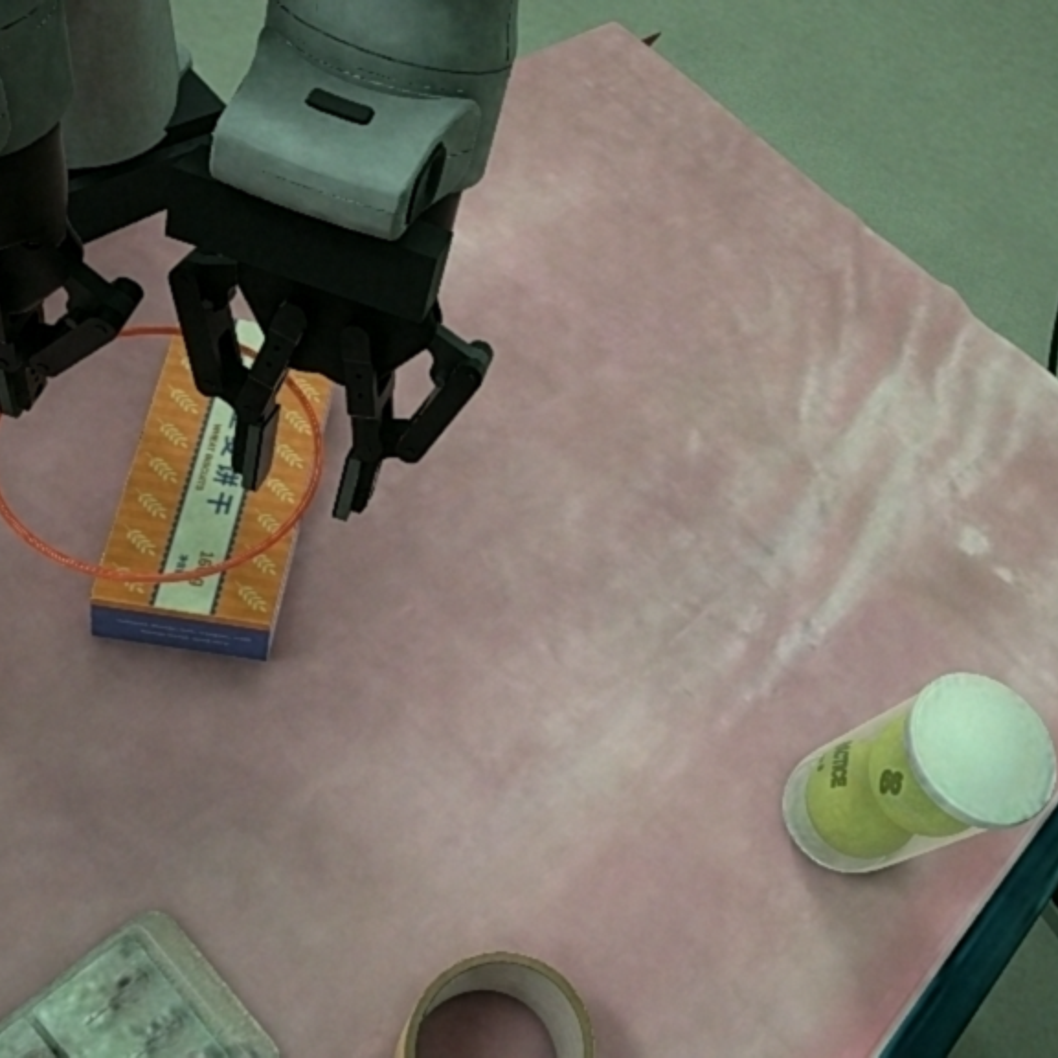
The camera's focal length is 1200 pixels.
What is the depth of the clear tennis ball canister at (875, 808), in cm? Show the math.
True size ≈ 7.1 cm
Endpoints: (839, 738), (903, 861)
Size in the image = √((903 - 839)² + (861 - 738)²) = 139 px
Depth = focal length × true size / size in the image = 1200 × 7.1 / 139 = 61.3 cm
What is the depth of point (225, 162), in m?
0.378
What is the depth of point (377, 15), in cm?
39.1
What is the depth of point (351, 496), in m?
0.540
